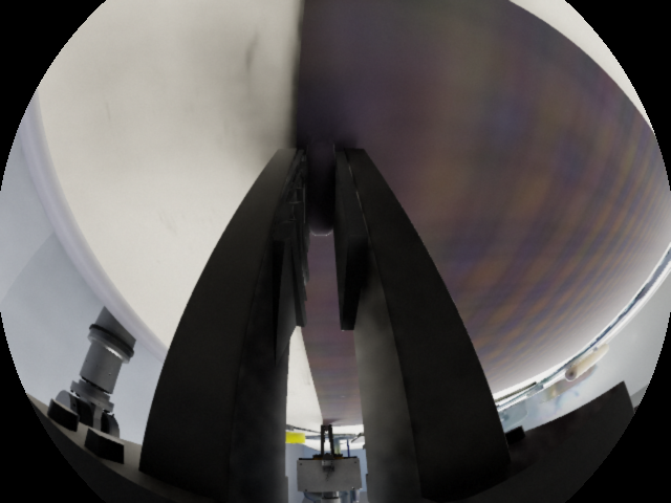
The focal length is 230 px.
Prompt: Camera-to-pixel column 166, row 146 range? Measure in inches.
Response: about 3.0 inches

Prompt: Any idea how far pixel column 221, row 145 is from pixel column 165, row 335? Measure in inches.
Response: about 8.1 inches

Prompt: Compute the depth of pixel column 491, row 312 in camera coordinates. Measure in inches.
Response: about 6.7 inches

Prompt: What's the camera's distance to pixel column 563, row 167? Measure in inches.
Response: about 3.2 inches

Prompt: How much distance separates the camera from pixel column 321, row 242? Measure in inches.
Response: about 3.9 inches

